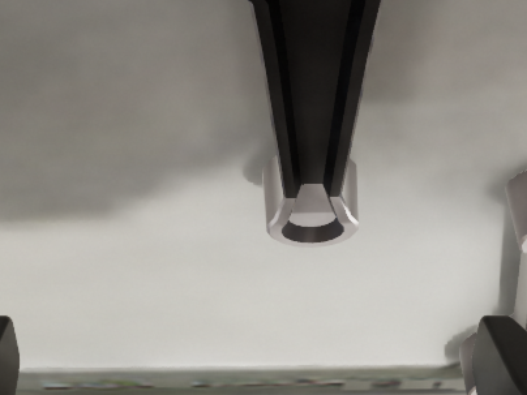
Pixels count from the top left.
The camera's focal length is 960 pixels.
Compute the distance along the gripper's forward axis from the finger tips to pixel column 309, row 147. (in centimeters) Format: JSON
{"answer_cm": 5.2}
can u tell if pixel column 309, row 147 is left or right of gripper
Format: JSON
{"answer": "right"}
